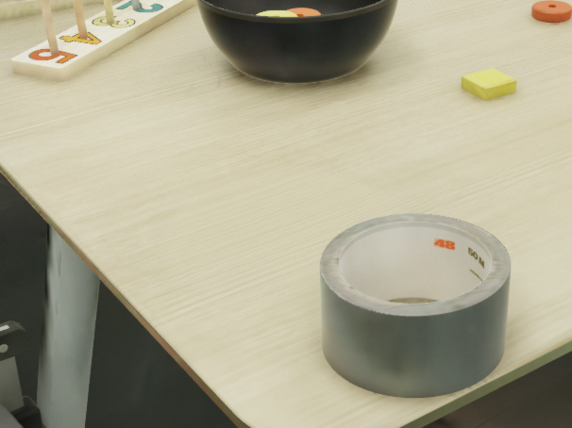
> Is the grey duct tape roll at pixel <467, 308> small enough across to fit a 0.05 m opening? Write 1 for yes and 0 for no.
0
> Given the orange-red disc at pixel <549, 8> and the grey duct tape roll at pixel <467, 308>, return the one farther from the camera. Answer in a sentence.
Between the orange-red disc at pixel <549, 8> and the grey duct tape roll at pixel <467, 308>, the one lying at greater depth is the orange-red disc.
